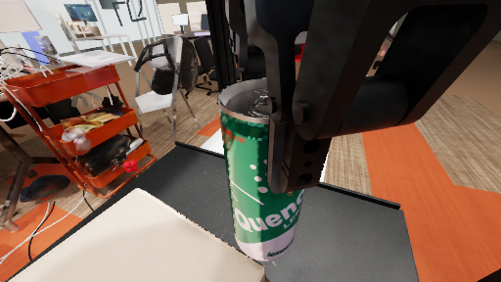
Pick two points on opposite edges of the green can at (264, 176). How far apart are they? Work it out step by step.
Actual size: about 12.9 cm
Opposite edges: (252, 79), (275, 259)
Size in the image = sqrt((275 - 252)^2 + (259 - 79)^2) = 181 px
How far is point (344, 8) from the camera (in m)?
0.023
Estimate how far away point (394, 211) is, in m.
0.303
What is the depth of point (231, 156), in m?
0.092
